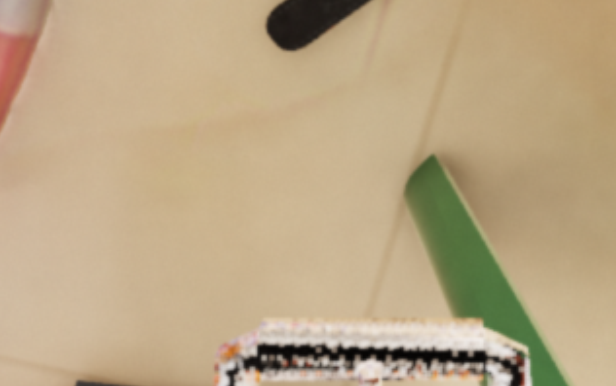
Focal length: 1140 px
Q: distance from camera to the single black strap at (316, 18)?
[A] 43 cm
[B] 25 cm
A: A
Q: How far away from the viewer does point (457, 84) sit?
[A] 45 cm
[B] 90 cm
A: A
Q: depth from camera for point (613, 106)
[A] 9 cm
[B] 26 cm
[C] 44 cm
[D] 15 cm
A: C
Q: How far is point (100, 90) from me, looking through this camera?
[A] 389 cm
[B] 93 cm
[C] 190 cm
[D] 46 cm
A: D
Q: Taking depth into account, what's the distance between point (178, 351) and the single black strap at (316, 18)?
[A] 8 cm
[B] 16 cm
A: B
Q: If I'm looking through this camera, how far away is point (178, 351)?
[A] 50 cm
[B] 8 cm
[C] 14 cm
[D] 27 cm
A: A
